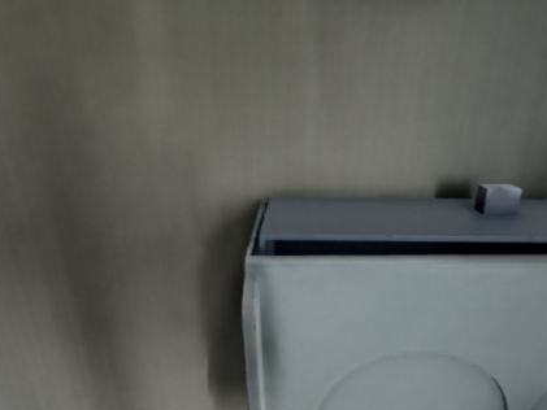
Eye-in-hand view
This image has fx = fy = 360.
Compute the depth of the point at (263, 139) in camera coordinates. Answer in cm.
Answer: 20
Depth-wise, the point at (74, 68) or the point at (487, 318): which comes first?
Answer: point at (487, 318)
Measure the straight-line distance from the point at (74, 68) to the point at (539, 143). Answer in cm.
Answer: 25
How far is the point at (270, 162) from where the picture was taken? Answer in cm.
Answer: 20
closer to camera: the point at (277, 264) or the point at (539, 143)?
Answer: point at (277, 264)
